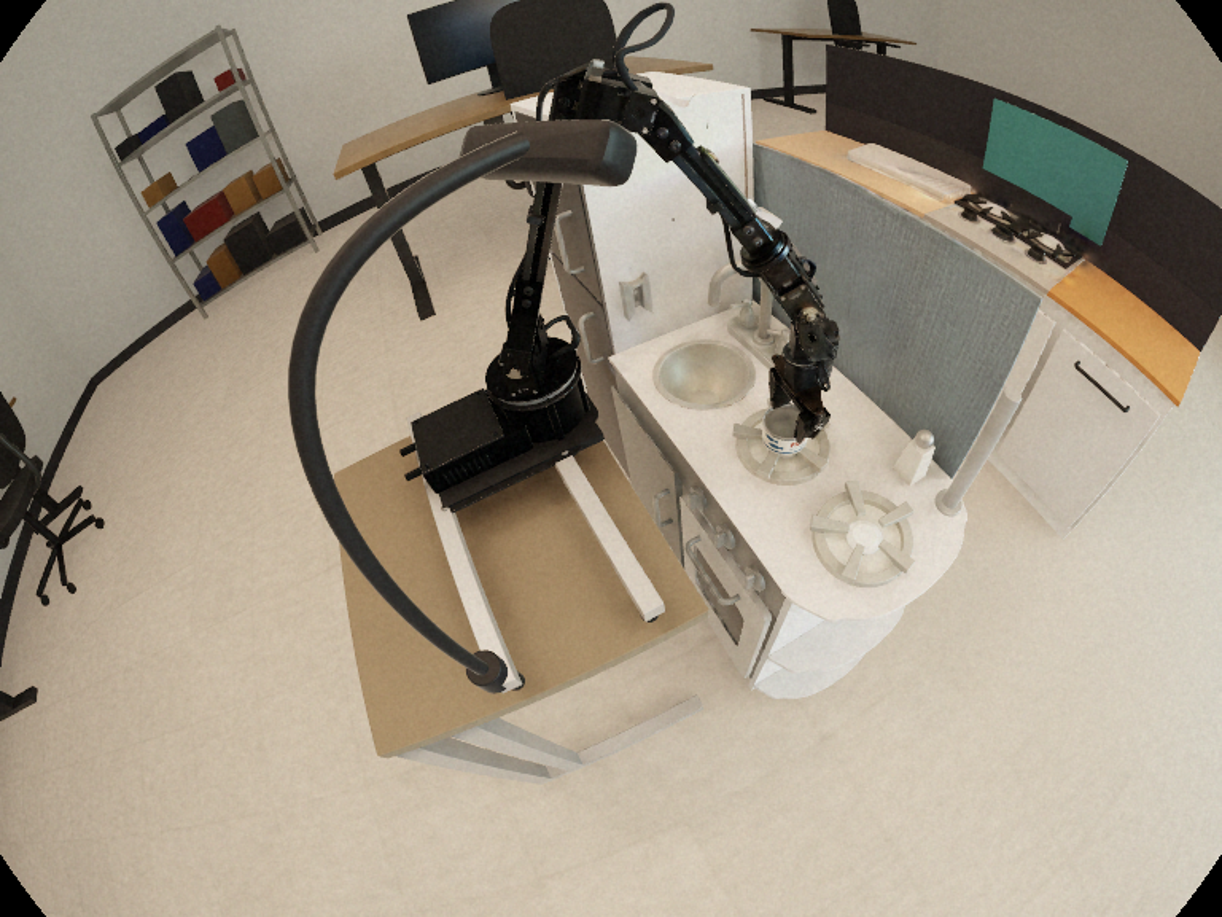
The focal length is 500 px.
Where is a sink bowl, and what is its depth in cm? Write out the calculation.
Location: (723, 382)
Endpoints: (652, 374), (755, 374)
Span in the image = 755 - 652 = 103 px
Actual span ~ 16.2 cm
Depth = focal length * actual span / span in the image = 500 * 16.2 / 103 = 78.6 cm
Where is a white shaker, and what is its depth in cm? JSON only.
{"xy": [923, 446], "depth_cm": 53.5}
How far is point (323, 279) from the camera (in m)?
0.155
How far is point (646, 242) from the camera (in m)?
0.698
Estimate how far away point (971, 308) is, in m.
0.435
